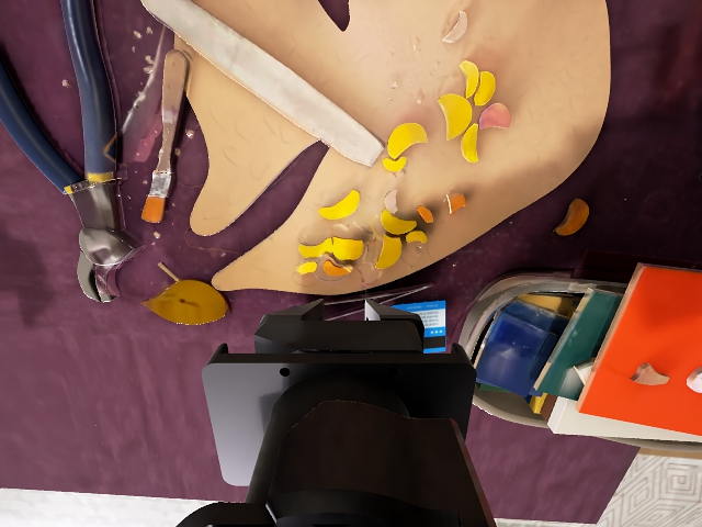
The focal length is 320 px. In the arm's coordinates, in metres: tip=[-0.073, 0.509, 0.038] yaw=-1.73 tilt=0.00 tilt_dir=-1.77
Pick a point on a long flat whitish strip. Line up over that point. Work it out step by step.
Long flat whitish strip: pixel (229, 60)
Going straight down, the gripper lands at: (345, 279)
Error right in the picture: about -0.075 m
Error up in the picture: about 0.158 m
Picture right, in the arm's axes = (cos(yaw), sin(yaw)) = (cos(-1.73), sin(-1.73)) = (-0.159, -0.987)
Picture up, in the arm's axes = (-sin(yaw), cos(yaw)) = (0.987, -0.159)
Move = error right * picture right + error up * picture up = -0.075 * (-0.159, -0.987) + 0.158 * (0.987, -0.159) = (0.168, 0.049) m
Target = tip + move = (-0.073, 0.509) + (0.168, 0.049) = (0.095, 0.558) m
Distance to move = sqrt(0.168^2 + 0.049^2) = 0.175 m
Already lined up (within 0.02 m)? 0.175 >= 0.02, so no
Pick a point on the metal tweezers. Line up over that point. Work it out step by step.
Metal tweezers: pixel (387, 295)
Going straight down, the gripper lands at: (345, 279)
Error right in the picture: about 0.036 m
Error up in the picture: about -0.014 m
Picture right, in the arm's axes = (cos(yaw), sin(yaw)) = (cos(-1.73), sin(-1.73)) = (-0.159, -0.987)
Picture up, in the arm's axes = (-sin(yaw), cos(yaw)) = (0.987, -0.159)
Move = error right * picture right + error up * picture up = 0.036 * (-0.159, -0.987) + (-0.014) * (0.987, -0.159) = (-0.020, -0.033) m
Target = tip + move = (-0.073, 0.509) + (-0.020, -0.033) = (-0.093, 0.476) m
Distance to move = sqrt((-0.020)^2 + (-0.033)^2) = 0.039 m
Already lined up (within 0.02 m)? 0.039 >= 0.02, so no
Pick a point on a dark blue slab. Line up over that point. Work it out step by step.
Dark blue slab: pixel (510, 336)
Going straight down, the gripper lands at: (345, 279)
Error right in the picture: about 0.130 m
Error up in the picture: about -0.034 m
Picture right, in the arm's axes = (cos(yaw), sin(yaw)) = (cos(-1.73), sin(-1.73)) = (-0.159, -0.987)
Picture up, in the arm's axes = (-sin(yaw), cos(yaw)) = (0.987, -0.159)
Move = error right * picture right + error up * picture up = 0.130 * (-0.159, -0.987) + (-0.034) * (0.987, -0.159) = (-0.054, -0.123) m
Target = tip + move = (-0.073, 0.509) + (-0.054, -0.123) = (-0.127, 0.386) m
Distance to move = sqrt((-0.054)^2 + (-0.123)^2) = 0.134 m
Already lined up (within 0.02 m)? 0.134 >= 0.02, so no
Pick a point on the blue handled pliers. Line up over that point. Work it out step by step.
Blue handled pliers: pixel (83, 40)
Going straight down, the gripper lands at: (345, 279)
Error right in the picture: about -0.167 m
Error up in the picture: about 0.169 m
Picture right, in the arm's axes = (cos(yaw), sin(yaw)) = (cos(-1.73), sin(-1.73)) = (-0.159, -0.987)
Picture up, in the arm's axes = (-sin(yaw), cos(yaw)) = (0.987, -0.159)
Move = error right * picture right + error up * picture up = -0.167 * (-0.159, -0.987) + 0.169 * (0.987, -0.159) = (0.193, 0.138) m
Target = tip + move = (-0.073, 0.509) + (0.193, 0.138) = (0.120, 0.647) m
Distance to move = sqrt(0.193^2 + 0.138^2) = 0.237 m
Already lined up (within 0.02 m)? 0.237 >= 0.02, so no
